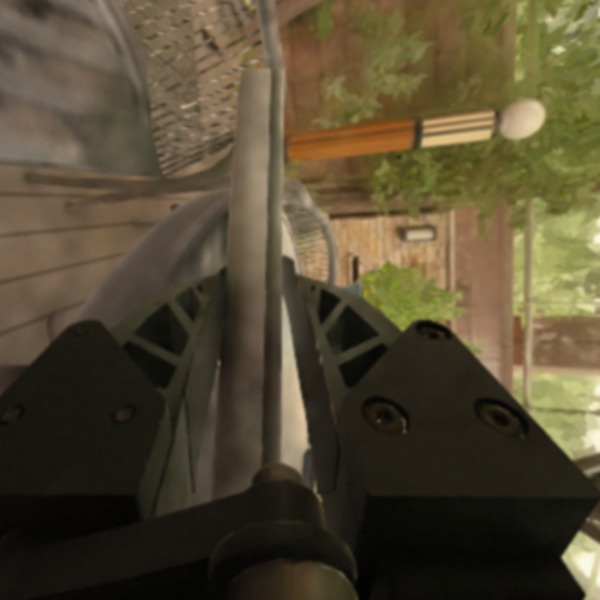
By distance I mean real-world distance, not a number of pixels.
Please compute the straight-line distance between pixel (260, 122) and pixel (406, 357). about 0.096 meters
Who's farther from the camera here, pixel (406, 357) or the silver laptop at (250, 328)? the silver laptop at (250, 328)
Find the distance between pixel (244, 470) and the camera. about 0.090 meters
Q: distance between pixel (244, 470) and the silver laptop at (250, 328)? about 0.037 meters
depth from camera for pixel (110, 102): about 0.450 meters
